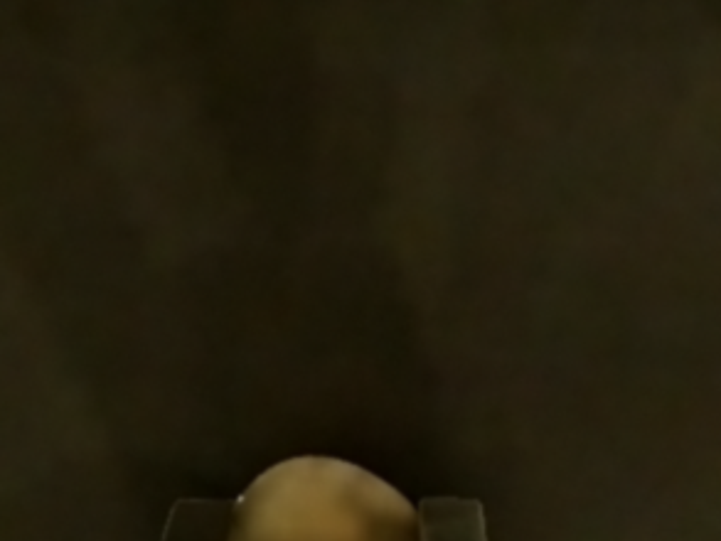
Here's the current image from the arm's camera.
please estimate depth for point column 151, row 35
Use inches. Its depth is about 6.9 inches.
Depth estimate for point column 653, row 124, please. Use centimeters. Close to 17.6 centimeters.
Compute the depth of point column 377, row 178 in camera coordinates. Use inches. Point column 377, row 178 sits about 7.0 inches away.
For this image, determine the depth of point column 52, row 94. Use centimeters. Depth: 17.6 centimeters.
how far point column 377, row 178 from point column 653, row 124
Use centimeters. Approximately 3.1 centimeters.
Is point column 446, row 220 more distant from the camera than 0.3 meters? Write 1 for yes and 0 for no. 0
